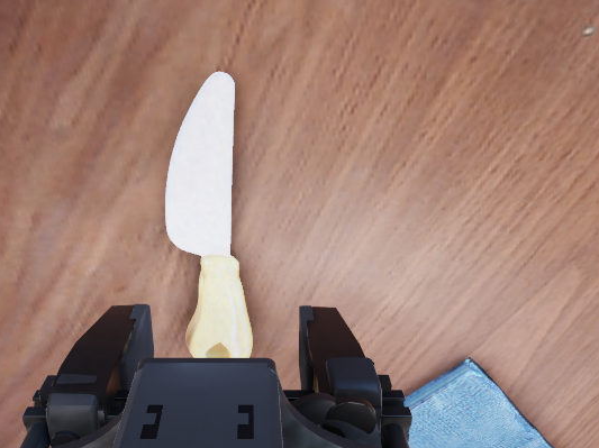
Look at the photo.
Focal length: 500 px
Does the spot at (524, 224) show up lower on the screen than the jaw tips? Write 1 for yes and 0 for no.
0
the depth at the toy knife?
about 19.5 cm
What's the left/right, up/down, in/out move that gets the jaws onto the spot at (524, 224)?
12.1 cm right, 1.8 cm up and 4.4 cm forward
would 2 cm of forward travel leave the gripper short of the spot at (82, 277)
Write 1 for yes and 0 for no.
1
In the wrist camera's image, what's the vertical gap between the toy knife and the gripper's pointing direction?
3.4 cm up
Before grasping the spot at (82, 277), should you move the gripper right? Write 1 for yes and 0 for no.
0
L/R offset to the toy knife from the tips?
0.8 cm left
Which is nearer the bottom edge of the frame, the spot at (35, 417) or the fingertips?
the spot at (35, 417)
